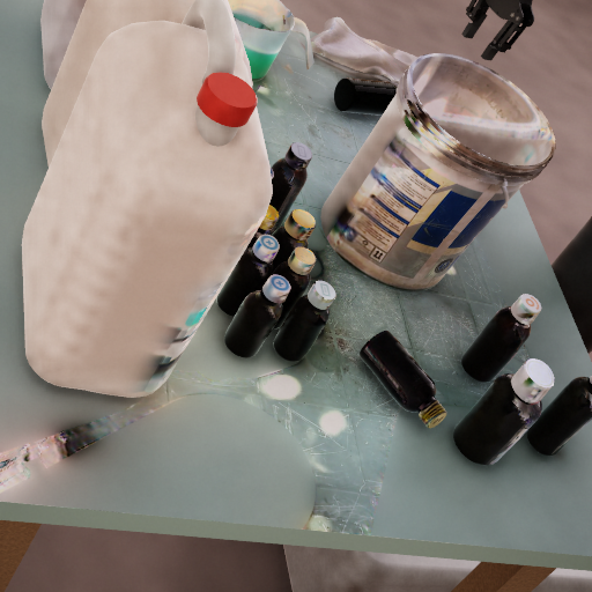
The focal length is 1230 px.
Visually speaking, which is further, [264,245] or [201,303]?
[264,245]

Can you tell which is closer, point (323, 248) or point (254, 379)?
point (254, 379)

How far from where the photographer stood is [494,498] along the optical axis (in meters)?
1.385

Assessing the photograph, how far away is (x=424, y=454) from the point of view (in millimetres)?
1384

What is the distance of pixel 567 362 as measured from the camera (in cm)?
161.8

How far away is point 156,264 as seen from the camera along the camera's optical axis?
43.28 inches

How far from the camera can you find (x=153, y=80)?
107.4cm

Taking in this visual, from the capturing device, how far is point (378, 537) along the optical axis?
1274 mm

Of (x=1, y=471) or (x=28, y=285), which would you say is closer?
(x=1, y=471)

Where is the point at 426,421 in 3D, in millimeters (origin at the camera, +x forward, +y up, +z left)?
(1389, -141, -147)

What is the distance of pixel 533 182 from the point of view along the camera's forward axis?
339.3 cm

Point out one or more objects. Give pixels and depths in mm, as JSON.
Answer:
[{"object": "white jerry can", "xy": [180, 194], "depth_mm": 1045}, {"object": "dark bottle", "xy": [380, 359], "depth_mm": 1409}]

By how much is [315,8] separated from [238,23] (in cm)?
190.3

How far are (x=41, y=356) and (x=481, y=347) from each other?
0.555 meters

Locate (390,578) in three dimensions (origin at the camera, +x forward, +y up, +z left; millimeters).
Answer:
(1894, -434, -145)

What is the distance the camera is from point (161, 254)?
109.1cm

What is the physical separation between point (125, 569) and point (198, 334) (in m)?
0.778

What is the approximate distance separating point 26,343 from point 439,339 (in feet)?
1.796
